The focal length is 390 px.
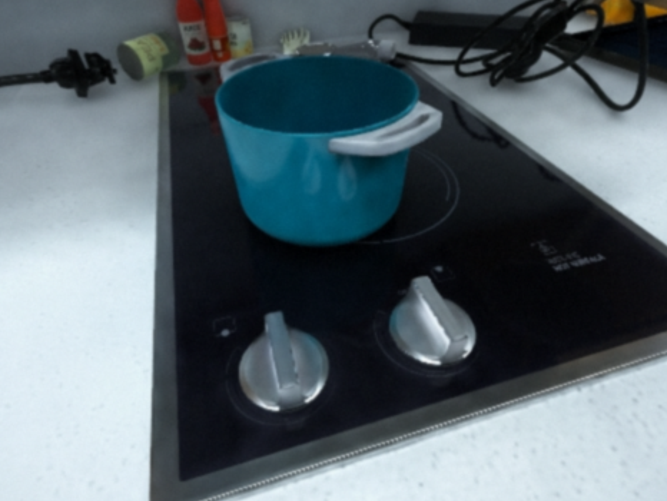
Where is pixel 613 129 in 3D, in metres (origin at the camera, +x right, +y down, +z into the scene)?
(0.253, -0.109, 0.363)

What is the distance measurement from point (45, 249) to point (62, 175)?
98mm

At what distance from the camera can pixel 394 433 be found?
0.527ft

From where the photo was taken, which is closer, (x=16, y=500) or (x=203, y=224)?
(x=16, y=500)

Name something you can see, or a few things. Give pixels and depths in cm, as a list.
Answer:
- green yellow container (161,47): 46.8 cm
- teal pot (285,125): 28.5 cm
- stove knob (268,364): 17.5 cm

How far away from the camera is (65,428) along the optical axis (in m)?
0.166

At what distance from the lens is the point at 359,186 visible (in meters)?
0.207

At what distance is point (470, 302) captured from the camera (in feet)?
0.691

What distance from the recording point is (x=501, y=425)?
16.8 cm

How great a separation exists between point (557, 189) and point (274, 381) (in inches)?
9.58

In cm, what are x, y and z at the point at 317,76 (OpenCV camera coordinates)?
(-1.2, -12.0, 27.0)

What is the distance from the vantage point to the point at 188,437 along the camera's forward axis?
159 mm

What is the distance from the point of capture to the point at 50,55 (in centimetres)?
47.8

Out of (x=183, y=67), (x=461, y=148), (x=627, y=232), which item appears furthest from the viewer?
(x=183, y=67)

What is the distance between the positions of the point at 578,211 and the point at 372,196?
0.499 ft

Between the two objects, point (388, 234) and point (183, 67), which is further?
point (183, 67)

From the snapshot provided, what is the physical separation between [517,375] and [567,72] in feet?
1.431

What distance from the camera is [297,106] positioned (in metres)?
0.281
